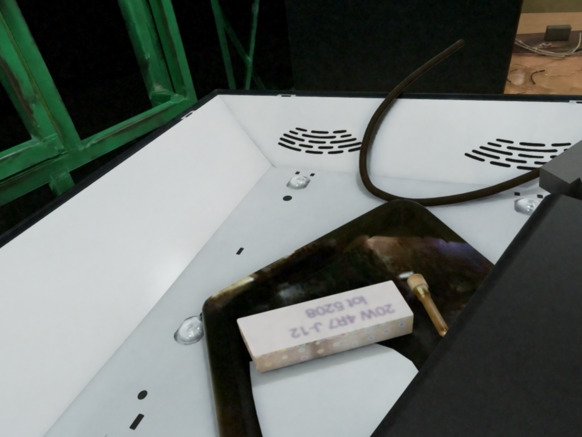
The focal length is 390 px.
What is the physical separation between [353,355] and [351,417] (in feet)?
0.09

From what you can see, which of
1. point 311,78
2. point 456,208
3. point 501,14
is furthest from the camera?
point 311,78

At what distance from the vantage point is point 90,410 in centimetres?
17.6

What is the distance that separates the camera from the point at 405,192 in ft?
0.91

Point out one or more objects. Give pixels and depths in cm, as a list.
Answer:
- television back cabinet (45, 209): 24.9 cm
- white cement resistor (343, 327): 17.2 cm
- small brown rod (422, 293): 18.9 cm

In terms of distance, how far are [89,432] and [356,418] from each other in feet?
0.37

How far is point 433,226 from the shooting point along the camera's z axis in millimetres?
225

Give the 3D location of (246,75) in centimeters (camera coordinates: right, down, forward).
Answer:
(-7.6, -24.3, 66.3)

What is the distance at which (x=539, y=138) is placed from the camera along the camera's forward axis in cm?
27.2

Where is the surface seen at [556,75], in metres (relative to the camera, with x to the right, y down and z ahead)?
(0.382, -0.206, 0.561)

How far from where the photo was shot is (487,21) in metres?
0.47

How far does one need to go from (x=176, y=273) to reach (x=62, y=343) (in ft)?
0.23

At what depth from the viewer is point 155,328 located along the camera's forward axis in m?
0.21

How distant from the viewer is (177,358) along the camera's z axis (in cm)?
19.0

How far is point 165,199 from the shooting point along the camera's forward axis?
277mm

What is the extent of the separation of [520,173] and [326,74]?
0.39m

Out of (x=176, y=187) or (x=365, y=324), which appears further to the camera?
(x=176, y=187)

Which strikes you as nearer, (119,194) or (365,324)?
(365,324)
